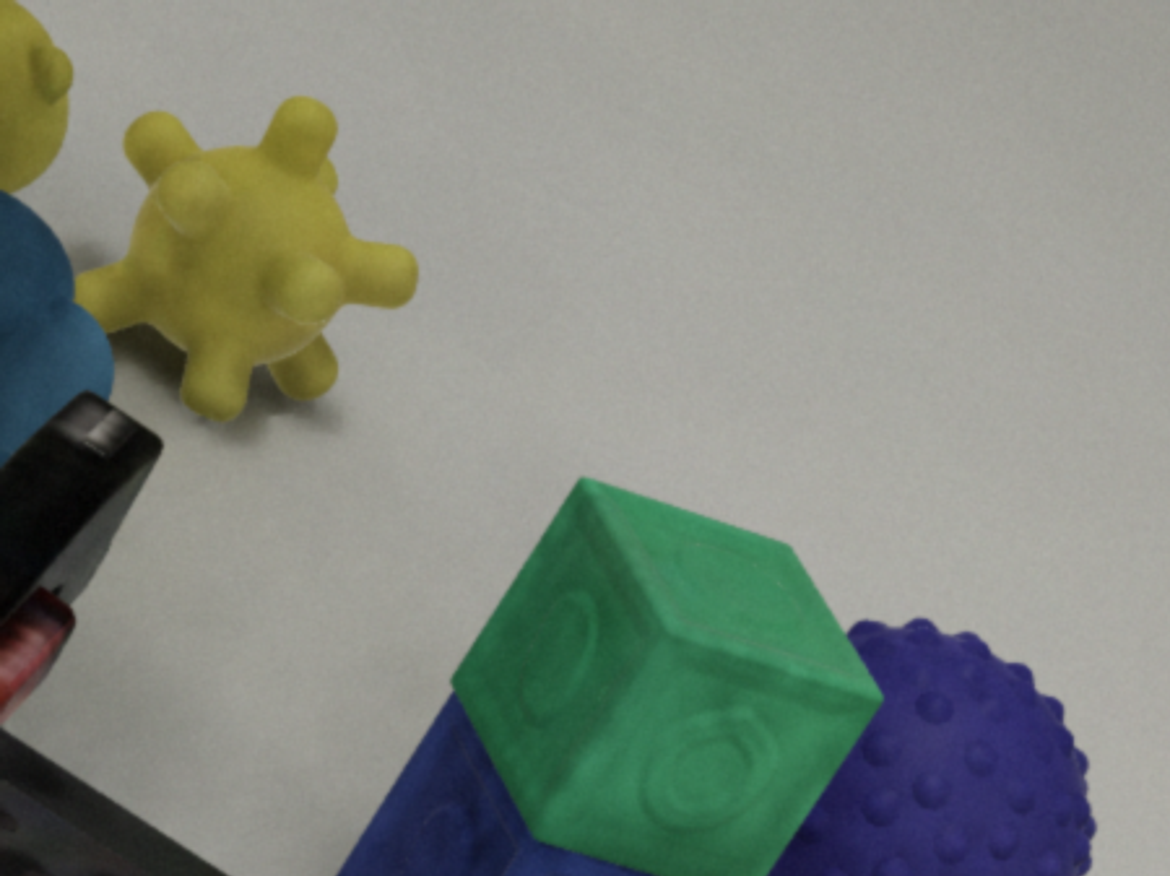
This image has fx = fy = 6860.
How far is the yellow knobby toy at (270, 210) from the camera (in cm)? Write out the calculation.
Real size ≈ 5.9 cm
Endpoints: (160, 332), (335, 140)
Size in the image = √((335 − 160)² + (332 − 140)²) = 260 px
Distance = focal length × real size ÷ size in the image = 6860 × 5.9 ÷ 260 = 155.7 cm
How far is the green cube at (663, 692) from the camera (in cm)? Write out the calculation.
Real size ≈ 7.5 cm
Endpoints: (507, 592), (821, 794)
Size in the image = √((821 − 507)² + (794 − 592)²) = 373 px
Distance = focal length × real size ÷ size in the image = 6860 × 7.5 ÷ 373 = 137.9 cm
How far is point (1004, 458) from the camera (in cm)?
182.9
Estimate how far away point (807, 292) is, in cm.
184.9
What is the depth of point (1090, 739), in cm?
169.8
